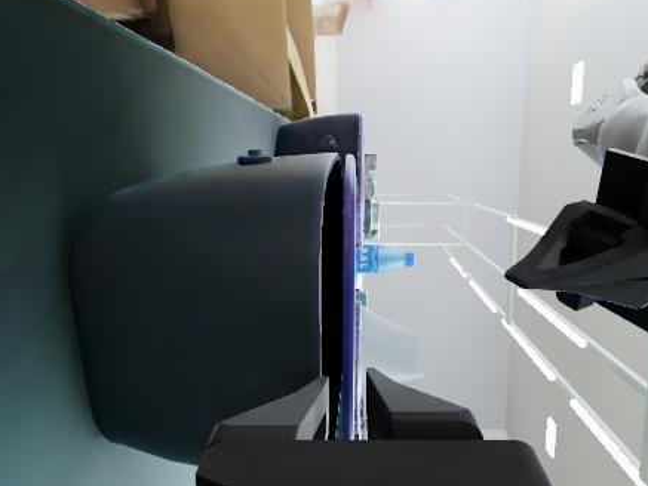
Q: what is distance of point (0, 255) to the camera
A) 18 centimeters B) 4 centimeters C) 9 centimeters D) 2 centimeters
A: A
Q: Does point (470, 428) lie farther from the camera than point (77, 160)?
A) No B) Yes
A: A
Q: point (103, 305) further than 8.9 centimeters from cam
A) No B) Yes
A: B
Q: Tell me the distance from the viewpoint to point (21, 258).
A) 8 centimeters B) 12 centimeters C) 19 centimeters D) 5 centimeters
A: C
